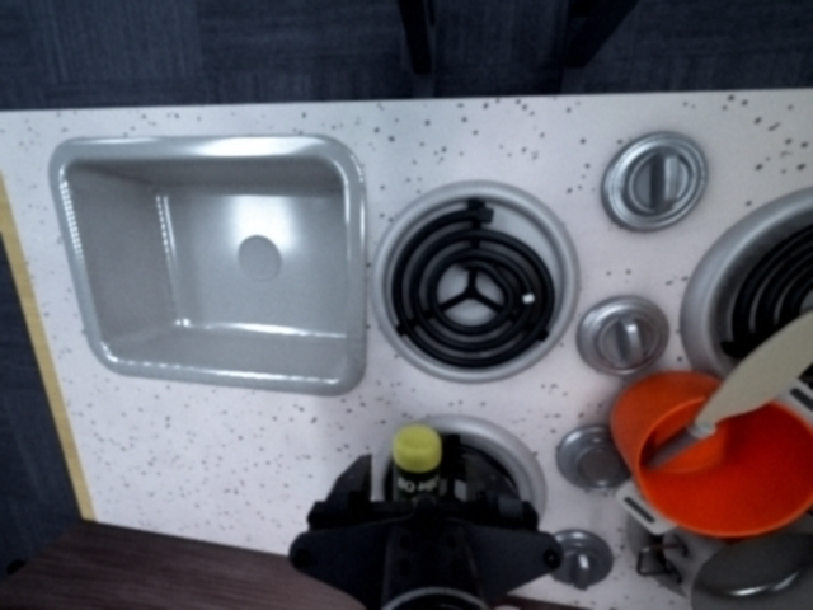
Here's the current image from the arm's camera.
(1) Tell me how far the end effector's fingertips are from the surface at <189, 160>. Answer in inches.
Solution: About 10.2in straight-line.
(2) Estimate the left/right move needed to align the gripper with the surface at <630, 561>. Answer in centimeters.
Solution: About 17.1cm to the right, I think.
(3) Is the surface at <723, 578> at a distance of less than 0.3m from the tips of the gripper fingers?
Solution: Yes.
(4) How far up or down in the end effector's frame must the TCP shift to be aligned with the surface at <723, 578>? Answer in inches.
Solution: Move the gripper 3.4in down.
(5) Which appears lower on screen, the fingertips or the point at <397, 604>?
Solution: The point at <397, 604> is lower in the image.
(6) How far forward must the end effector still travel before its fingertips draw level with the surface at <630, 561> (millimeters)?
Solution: Estimated 72mm.
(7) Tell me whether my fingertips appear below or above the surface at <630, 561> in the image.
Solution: In the image, the fingertips are above the surface at <630, 561>.
